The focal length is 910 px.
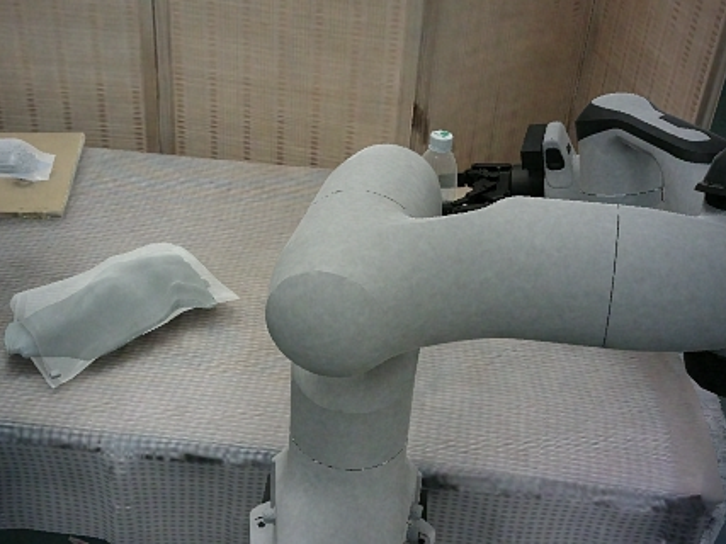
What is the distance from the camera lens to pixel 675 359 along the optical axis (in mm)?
1228

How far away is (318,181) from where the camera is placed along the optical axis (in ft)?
5.21

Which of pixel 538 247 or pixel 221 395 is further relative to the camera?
pixel 221 395

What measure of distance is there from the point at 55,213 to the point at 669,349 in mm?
1039

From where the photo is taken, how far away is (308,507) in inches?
32.06

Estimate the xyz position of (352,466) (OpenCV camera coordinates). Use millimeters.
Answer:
(-9, 170, 800)

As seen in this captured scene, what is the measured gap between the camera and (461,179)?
4.339 ft

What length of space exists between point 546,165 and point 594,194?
0.337 feet

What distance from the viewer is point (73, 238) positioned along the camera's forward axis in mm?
1381

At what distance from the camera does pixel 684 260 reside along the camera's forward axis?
0.64m

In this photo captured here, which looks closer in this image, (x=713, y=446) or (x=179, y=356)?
(x=713, y=446)

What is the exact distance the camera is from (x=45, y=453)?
1058 mm

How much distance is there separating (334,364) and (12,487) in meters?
0.63

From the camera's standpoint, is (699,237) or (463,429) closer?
(699,237)

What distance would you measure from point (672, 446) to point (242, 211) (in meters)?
0.75

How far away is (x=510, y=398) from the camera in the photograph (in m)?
1.14

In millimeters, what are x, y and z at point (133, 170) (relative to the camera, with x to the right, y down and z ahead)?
(-397, -175, 1576)
